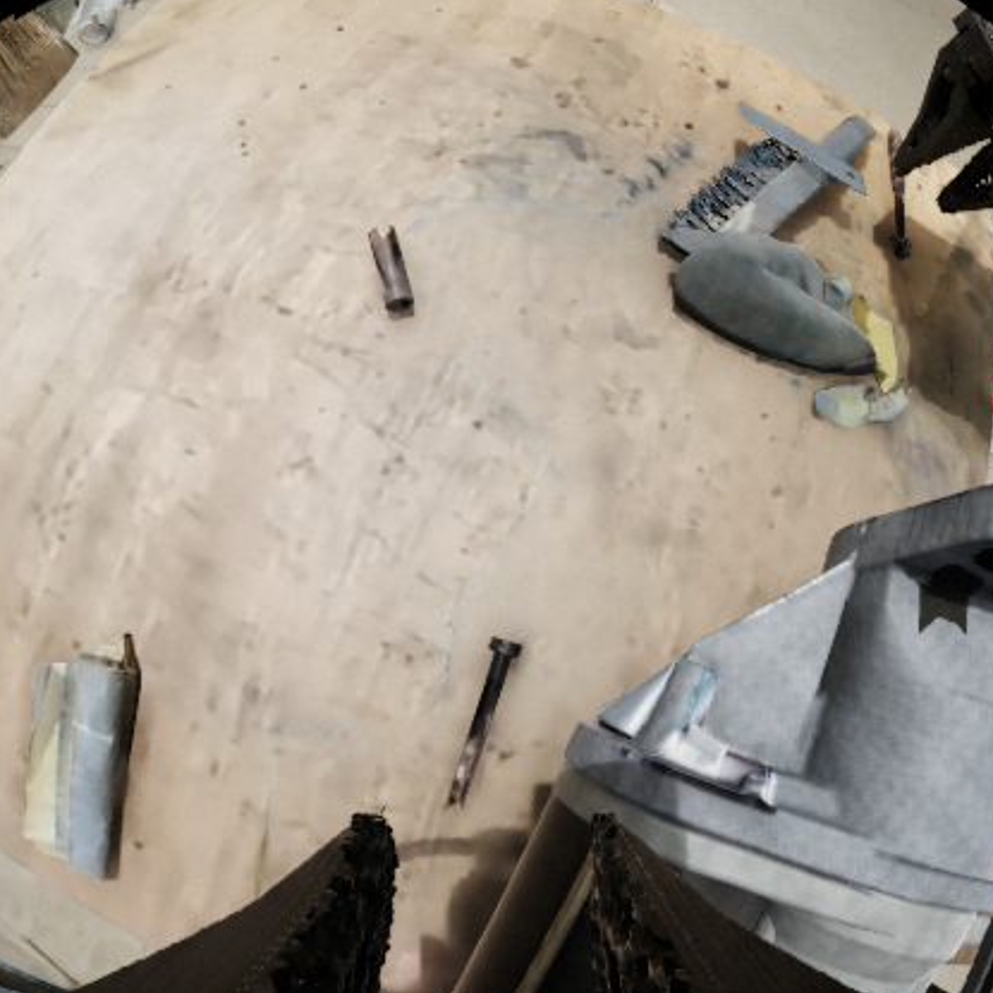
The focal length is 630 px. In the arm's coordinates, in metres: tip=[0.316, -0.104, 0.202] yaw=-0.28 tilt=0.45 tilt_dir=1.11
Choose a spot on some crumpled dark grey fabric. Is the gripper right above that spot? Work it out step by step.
Crumpled dark grey fabric: at (781, 288)
Spot straight below the gripper: (464, 717)
Offset right in the image ~ 0.135 m
Offset up in the image ~ 0.186 m
Image right, in the arm's axes = (cos(yaw), sin(yaw)) = (cos(-0.28), sin(-0.28)) = (0.961, -0.276)
Image up, in the arm's axes = (-sin(yaw), cos(yaw)) = (0.276, 0.961)
Move = offset right * image right + offset up * image up = 0.135 * (0.961, -0.276) + 0.186 * (0.276, 0.961) = (0.181, 0.141) m
Goal = tip + move = (0.316, -0.104) + (0.181, 0.141) = (0.497, 0.037) m
Distance to move = sqrt(0.181**2 + 0.141**2) = 0.229 m
Lined up (within 0.02 m)? 0.229 >= 0.02, so no
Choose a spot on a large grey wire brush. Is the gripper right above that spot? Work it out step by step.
Large grey wire brush: at (764, 195)
Spot straight below the gripper: (464, 717)
Offset right in the image ~ 0.146 m
Offset up in the image ~ 0.253 m
Image right, in the arm's axes = (cos(yaw), sin(yaw)) = (cos(-0.28), sin(-0.28)) = (0.961, -0.276)
Image up, in the arm's axes = (-sin(yaw), cos(yaw)) = (0.276, 0.961)
Move = offset right * image right + offset up * image up = 0.146 * (0.961, -0.276) + 0.253 * (0.276, 0.961) = (0.210, 0.203) m
Goal = tip + move = (0.316, -0.104) + (0.210, 0.203) = (0.526, 0.099) m
Distance to move = sqrt(0.210**2 + 0.203**2) = 0.292 m
Lined up (within 0.02 m)? 0.292 >= 0.02, so no
